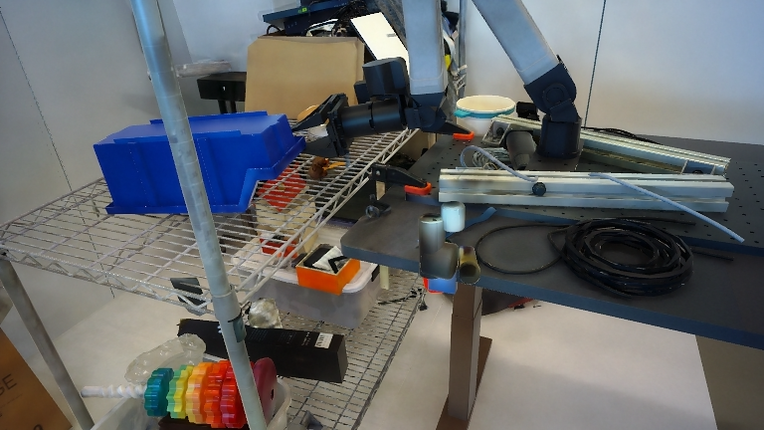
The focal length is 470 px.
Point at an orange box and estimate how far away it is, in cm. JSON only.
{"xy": [325, 263], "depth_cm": 130.9}
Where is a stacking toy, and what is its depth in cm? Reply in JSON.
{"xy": [207, 383], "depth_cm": 97.8}
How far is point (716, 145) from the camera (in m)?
0.908
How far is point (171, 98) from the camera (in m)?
0.494
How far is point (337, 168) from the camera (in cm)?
219.1
